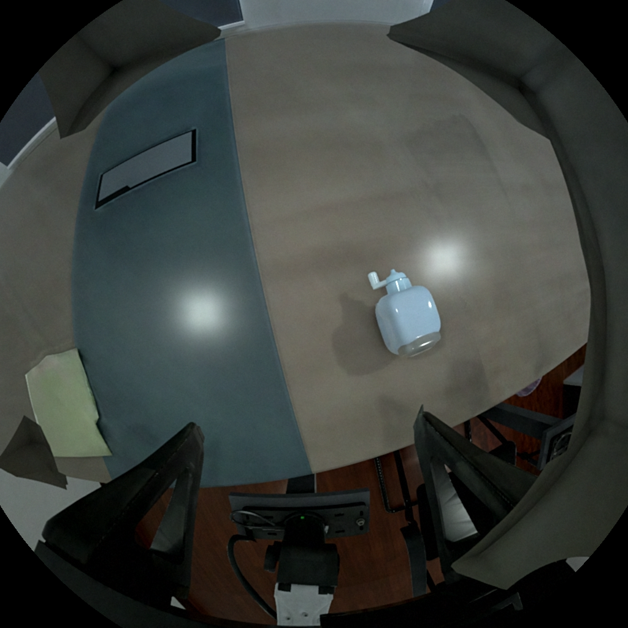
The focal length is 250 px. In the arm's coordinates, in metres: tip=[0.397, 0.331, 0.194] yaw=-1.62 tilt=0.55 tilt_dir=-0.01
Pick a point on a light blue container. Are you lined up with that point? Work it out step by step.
Light blue container: pixel (411, 310)
Spot straight below the gripper: (311, 368)
Error right in the image ~ 0.109 m
Error up in the image ~ 0.066 m
Image right, in the arm's axes = (cos(yaw), sin(yaw)) = (cos(-1.62), sin(-1.62)) = (-0.049, -0.999)
Image up, in the arm's axes = (-sin(yaw), cos(yaw)) = (0.999, -0.049)
Move = error right * image right + error up * image up = 0.109 * (-0.049, -0.999) + 0.066 * (0.999, -0.049) = (0.061, -0.112) m
Goal = tip + move = (0.397, 0.331) + (0.061, -0.112) = (0.458, 0.219) m
Length of the move = sqrt(0.061**2 + (-0.112)**2) = 0.128 m
Lined up (within 0.02 m)? 0.128 >= 0.02, so no
